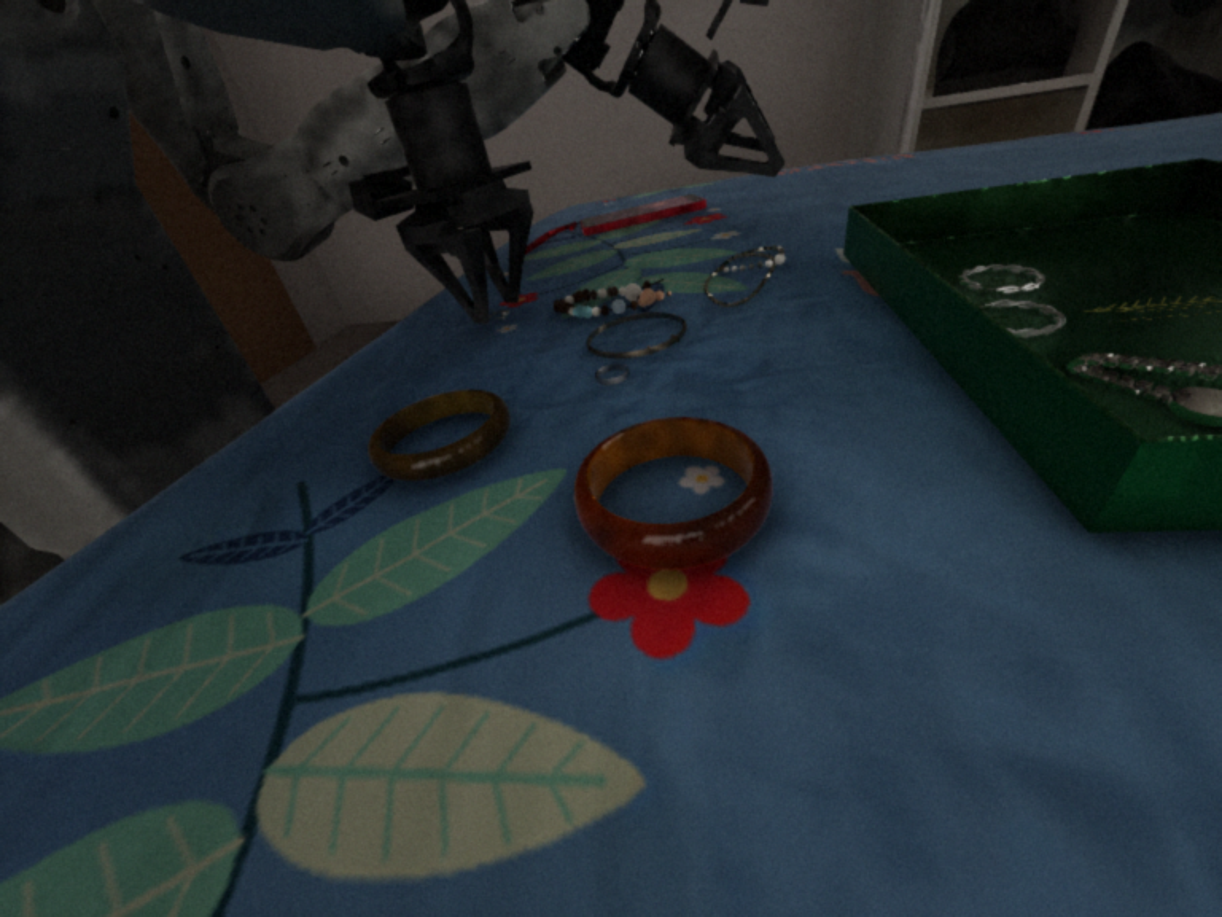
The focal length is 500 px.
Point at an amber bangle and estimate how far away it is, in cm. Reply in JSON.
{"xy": [654, 435], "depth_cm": 21.1}
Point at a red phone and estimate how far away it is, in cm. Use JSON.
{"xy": [587, 223], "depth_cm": 65.9}
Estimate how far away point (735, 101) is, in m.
0.415
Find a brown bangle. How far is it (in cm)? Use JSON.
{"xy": [416, 470], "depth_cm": 23.0}
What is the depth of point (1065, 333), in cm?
24.3
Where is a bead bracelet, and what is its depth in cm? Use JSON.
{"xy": [630, 295], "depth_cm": 39.5}
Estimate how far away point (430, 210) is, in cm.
37.9
